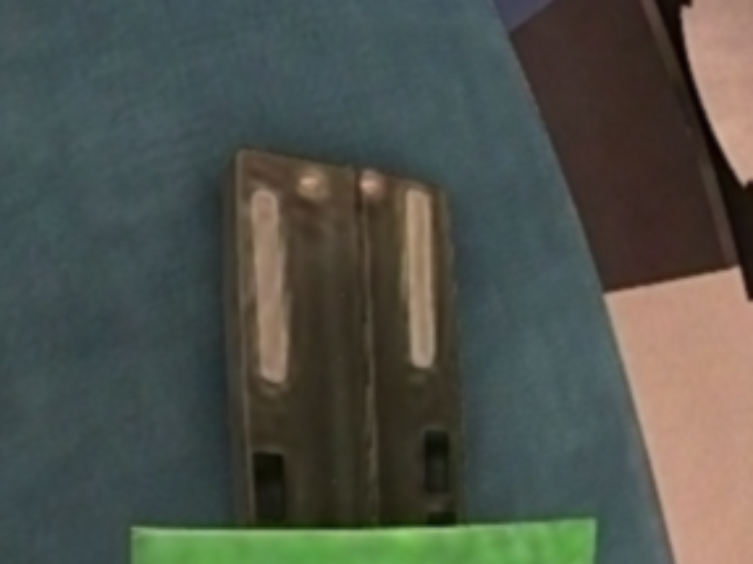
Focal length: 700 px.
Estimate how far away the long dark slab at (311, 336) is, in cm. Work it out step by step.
Actual size ≈ 5.8 cm
Edges: (226, 340), (458, 331)
Size in pixels = √((458 - 226)² + (340 - 331)²) = 232 px
Depth = focal length · actual size / size in pixels = 700 · 5.8 / 232 = 17.5 cm
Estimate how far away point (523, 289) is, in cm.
20.5
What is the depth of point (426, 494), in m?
0.170
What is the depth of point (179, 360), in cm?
16.5
